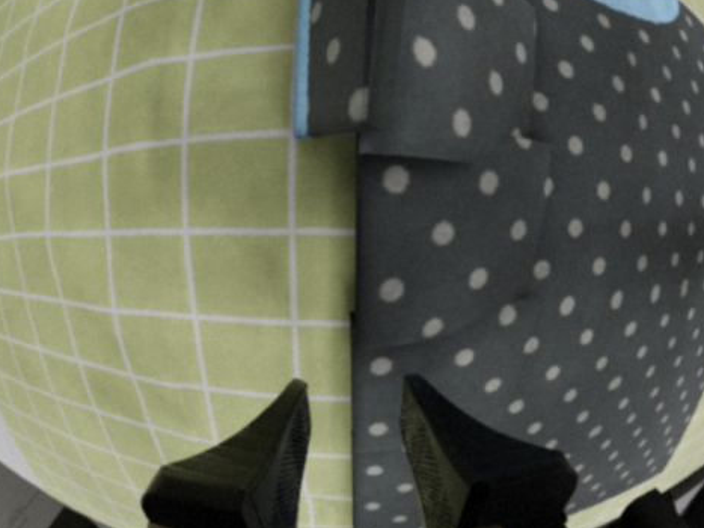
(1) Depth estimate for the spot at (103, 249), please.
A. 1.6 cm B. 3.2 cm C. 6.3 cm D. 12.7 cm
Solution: D
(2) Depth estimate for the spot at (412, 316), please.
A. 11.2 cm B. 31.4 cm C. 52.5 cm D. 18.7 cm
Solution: A
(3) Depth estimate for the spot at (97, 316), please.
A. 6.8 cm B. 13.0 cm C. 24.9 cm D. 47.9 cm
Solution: B
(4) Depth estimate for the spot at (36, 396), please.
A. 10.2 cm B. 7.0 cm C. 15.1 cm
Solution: C
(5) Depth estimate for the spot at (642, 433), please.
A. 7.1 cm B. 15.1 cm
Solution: B
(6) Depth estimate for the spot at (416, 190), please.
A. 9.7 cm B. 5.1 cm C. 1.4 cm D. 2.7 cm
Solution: A
